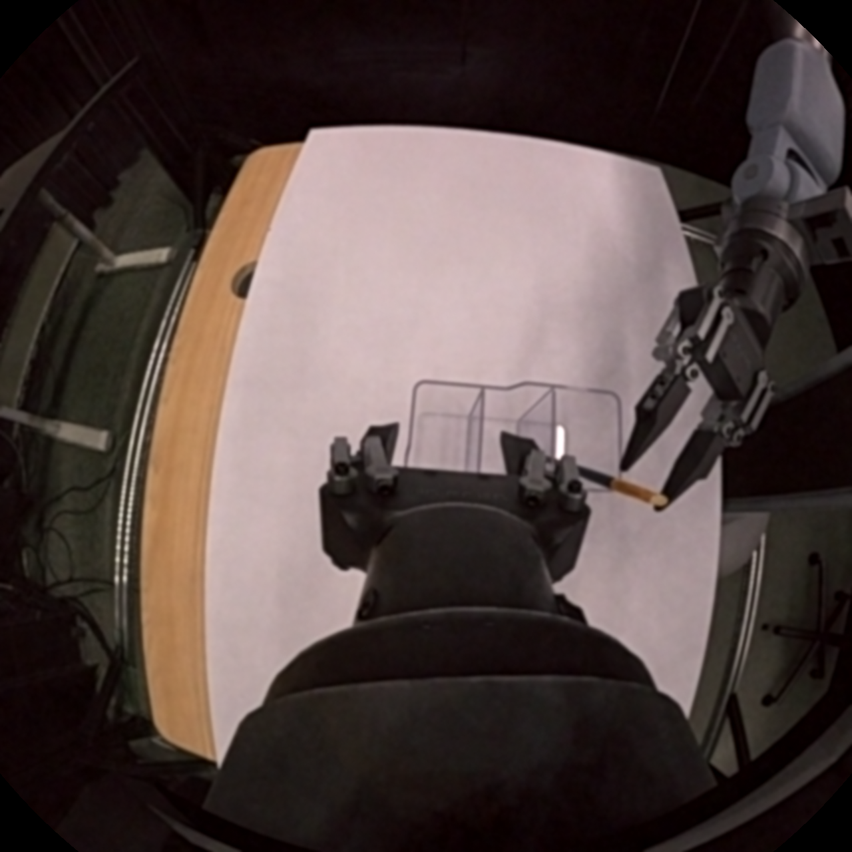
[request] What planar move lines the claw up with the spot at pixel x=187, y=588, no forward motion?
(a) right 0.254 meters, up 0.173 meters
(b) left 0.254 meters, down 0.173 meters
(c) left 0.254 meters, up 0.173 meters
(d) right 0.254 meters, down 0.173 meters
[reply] b
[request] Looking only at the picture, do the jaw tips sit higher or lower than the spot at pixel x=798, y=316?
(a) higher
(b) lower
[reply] b
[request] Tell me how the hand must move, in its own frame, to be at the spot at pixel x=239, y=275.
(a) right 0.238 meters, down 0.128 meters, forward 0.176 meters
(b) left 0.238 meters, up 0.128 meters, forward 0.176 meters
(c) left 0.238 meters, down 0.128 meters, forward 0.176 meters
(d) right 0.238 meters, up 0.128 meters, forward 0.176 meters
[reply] b
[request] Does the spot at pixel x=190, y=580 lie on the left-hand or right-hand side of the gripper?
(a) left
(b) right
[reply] a
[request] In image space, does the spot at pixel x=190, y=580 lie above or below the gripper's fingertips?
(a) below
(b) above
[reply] a
